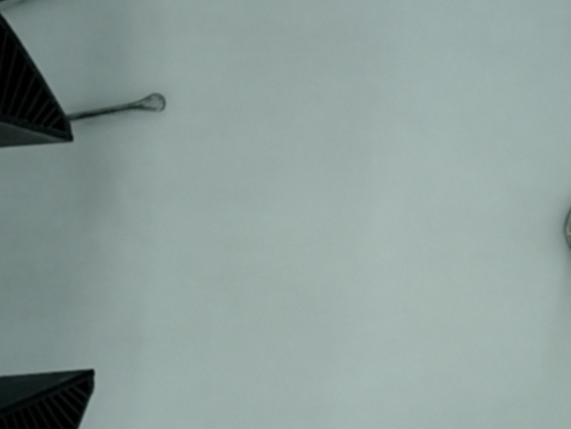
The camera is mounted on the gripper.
(1) distance camera point x=145, y=186
Solution: 27.1 centimetres
(2) From the viewpoint of this shot, is point x=55, y=321 under 40 centimetres away? (Y/N)
Solution: Y
(3) Depth estimate for point x=34, y=375, please.
Solution: 18.9 centimetres
(4) Under 61 centimetres from the camera, point x=186, y=46? (Y/N)
Solution: Y
